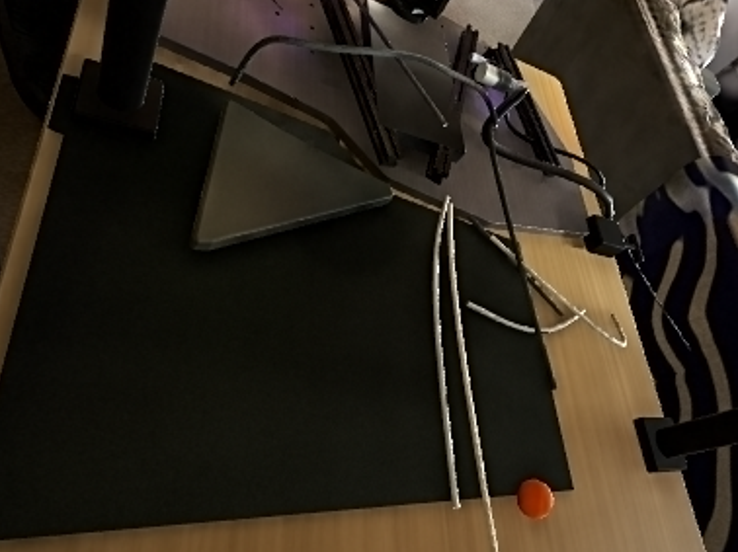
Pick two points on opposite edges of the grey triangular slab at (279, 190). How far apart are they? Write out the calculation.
Real size ≈ 14.2 cm
Edge pixels: (207, 173), (359, 210)
Size in the image = √((359 − 207)² + (210 − 173)²) = 156 px
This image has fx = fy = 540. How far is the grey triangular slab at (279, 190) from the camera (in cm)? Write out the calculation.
Distance from the camera = focal length × real size ÷ size in the image = 540 × 14.2 ÷ 156 = 49.2 cm
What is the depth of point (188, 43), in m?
0.51
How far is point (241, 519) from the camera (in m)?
0.37
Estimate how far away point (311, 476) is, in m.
0.40
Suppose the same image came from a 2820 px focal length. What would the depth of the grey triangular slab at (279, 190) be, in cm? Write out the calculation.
Distance from the camera = focal length × real size ÷ size in the image = 2820 × 14.2 ÷ 156 = 256.7 cm
